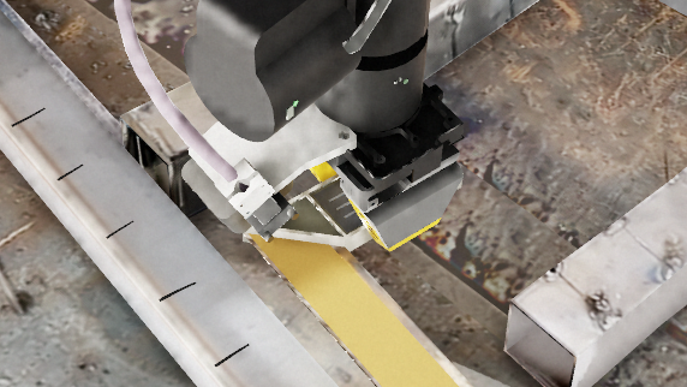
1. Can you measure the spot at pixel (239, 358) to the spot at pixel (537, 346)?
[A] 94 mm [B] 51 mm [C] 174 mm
C
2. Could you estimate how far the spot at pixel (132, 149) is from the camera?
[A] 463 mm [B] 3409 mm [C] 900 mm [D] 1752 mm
C
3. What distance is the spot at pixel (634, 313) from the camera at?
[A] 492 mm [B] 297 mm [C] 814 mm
C
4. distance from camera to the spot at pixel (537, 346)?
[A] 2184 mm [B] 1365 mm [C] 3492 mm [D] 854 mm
D
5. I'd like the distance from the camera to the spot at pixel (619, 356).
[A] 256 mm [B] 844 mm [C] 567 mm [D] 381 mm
B
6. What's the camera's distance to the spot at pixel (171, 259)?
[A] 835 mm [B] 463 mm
A
